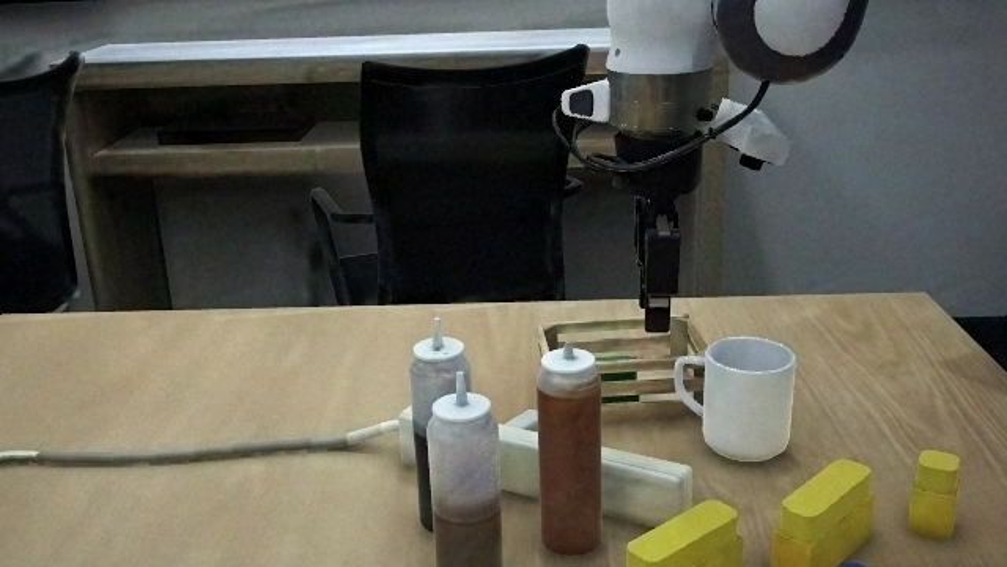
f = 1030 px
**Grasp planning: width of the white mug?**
about 4.1 in

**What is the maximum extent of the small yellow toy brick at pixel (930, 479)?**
about 2.6 in

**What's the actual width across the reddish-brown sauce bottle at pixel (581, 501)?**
about 1.8 in

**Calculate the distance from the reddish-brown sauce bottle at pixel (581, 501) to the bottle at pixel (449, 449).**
about 5.5 in

